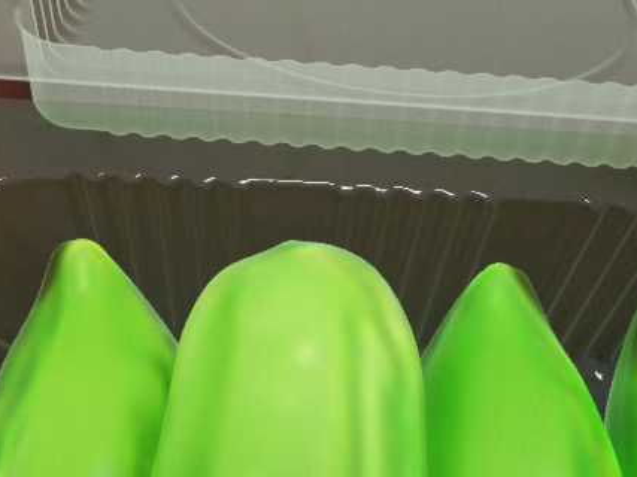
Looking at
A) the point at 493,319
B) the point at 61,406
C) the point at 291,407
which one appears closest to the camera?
the point at 291,407

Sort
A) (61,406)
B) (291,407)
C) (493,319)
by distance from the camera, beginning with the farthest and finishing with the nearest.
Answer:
(493,319)
(61,406)
(291,407)

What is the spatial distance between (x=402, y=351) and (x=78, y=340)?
0.064 meters

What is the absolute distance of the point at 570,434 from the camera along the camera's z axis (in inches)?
5.89

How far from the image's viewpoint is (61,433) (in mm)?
136

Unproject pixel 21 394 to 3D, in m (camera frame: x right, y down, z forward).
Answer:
(-0.057, 0.030, 0.146)

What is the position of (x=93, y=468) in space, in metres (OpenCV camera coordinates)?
(-0.039, 0.040, 0.132)

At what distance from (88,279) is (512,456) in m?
0.091

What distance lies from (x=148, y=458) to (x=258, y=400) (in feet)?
0.096

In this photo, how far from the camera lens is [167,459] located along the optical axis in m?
0.126

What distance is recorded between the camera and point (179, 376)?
0.137 m

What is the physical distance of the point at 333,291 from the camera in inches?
5.26

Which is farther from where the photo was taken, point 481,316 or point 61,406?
point 481,316

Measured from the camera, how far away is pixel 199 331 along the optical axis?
140 millimetres

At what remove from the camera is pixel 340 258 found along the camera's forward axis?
14.1cm

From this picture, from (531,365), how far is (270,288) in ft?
0.194

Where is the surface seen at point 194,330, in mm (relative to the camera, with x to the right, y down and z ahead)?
(-23, 17, 141)

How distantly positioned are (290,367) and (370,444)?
0.018 meters

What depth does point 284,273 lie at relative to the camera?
13.7 cm

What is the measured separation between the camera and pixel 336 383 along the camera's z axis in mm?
123

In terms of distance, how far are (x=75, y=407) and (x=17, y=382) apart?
0.017 meters

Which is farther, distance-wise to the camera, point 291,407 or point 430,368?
point 430,368
